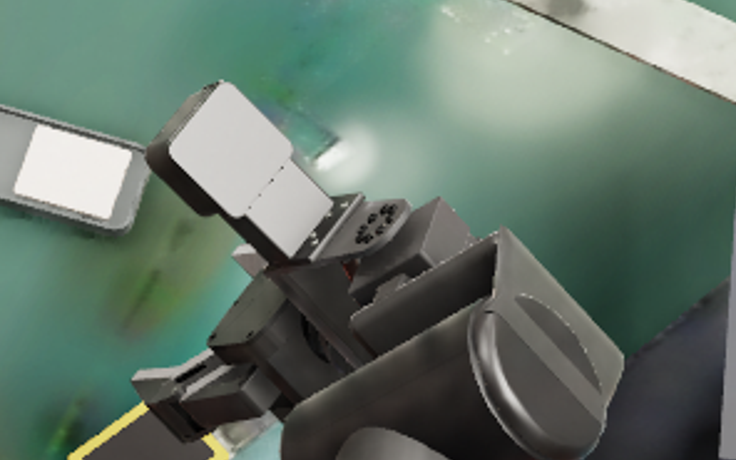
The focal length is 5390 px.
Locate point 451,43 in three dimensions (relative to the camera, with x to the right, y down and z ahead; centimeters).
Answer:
(4.3, -9.5, 274.9)

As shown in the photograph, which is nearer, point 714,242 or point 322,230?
point 322,230

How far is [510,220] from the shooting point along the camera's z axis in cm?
270.5

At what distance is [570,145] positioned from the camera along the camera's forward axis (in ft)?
8.943

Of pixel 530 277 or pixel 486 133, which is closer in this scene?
pixel 530 277

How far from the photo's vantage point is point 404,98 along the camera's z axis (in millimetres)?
2733

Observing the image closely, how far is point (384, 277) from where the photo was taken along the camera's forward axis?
2264mm

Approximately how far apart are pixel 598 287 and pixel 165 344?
218 mm

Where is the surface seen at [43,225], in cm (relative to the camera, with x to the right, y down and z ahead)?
(-16.2, -0.2, 269.1)

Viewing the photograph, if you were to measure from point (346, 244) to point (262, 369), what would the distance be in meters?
0.101

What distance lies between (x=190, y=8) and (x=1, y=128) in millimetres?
121

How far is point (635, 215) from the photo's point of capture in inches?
106.69

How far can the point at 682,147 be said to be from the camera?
8.951 ft

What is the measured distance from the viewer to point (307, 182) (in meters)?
2.315

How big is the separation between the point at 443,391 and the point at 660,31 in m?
0.618

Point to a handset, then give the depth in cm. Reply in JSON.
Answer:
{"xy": [3, 170], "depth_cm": 269.3}

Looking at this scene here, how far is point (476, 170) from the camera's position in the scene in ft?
8.914
